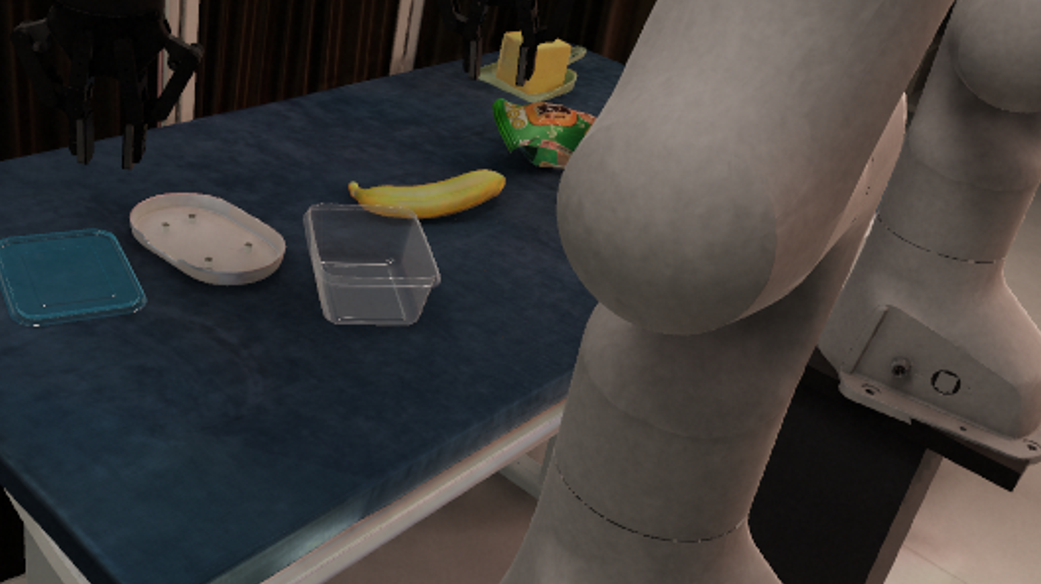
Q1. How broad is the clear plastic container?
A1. ~0.112 m.

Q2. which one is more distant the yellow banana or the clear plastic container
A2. The yellow banana.

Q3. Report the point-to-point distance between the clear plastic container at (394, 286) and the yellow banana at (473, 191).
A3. ~0.264 m.

